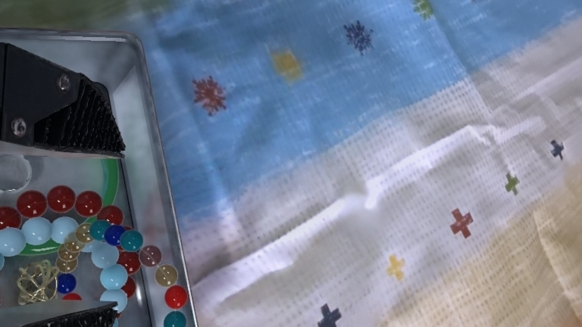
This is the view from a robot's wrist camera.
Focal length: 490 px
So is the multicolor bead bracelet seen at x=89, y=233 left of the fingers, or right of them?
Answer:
For the multicolor bead bracelet seen at x=89, y=233, it's left.
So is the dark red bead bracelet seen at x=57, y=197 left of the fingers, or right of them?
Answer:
For the dark red bead bracelet seen at x=57, y=197, it's left.
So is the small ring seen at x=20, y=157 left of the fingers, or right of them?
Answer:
For the small ring seen at x=20, y=157, it's left.
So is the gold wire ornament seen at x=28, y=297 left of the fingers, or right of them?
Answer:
For the gold wire ornament seen at x=28, y=297, it's left.
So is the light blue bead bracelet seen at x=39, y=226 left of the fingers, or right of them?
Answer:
For the light blue bead bracelet seen at x=39, y=226, it's left.
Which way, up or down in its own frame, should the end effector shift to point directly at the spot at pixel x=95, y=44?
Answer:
To aim directly at the spot at pixel x=95, y=44, the end effector must shift, in its own frame, up.
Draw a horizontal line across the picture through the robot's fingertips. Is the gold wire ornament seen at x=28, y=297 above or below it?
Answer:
The gold wire ornament seen at x=28, y=297 appears below the robot's fingertips in the picture.
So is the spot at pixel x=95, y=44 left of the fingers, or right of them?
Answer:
For the spot at pixel x=95, y=44, it's left.
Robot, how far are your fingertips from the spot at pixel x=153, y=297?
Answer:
approx 0.070 m
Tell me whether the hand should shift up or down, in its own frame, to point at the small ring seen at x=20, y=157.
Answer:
To aim directly at the small ring seen at x=20, y=157, the end effector must shift, in its own frame, up.
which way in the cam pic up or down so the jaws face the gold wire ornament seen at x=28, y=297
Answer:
The answer is down.
